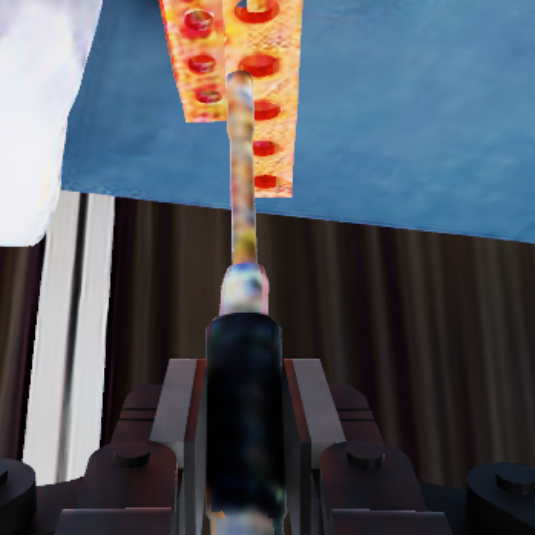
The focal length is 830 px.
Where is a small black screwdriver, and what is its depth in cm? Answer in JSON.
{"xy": [235, 498], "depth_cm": 14.4}
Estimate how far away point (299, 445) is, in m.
0.121
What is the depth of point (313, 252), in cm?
67.0
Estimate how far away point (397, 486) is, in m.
0.105
